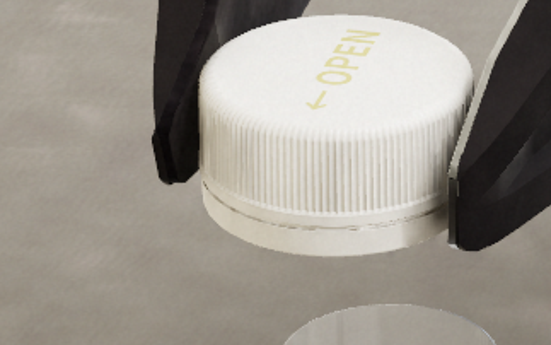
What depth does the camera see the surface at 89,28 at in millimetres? approx. 1126 mm
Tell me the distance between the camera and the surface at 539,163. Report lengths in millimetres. approx. 575 mm
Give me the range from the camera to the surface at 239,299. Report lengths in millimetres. approx. 1021 mm
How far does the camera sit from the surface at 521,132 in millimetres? approx. 566 mm
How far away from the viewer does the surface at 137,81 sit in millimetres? approx. 1104 mm
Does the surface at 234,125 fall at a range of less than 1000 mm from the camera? yes
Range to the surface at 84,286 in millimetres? approx. 1027 mm
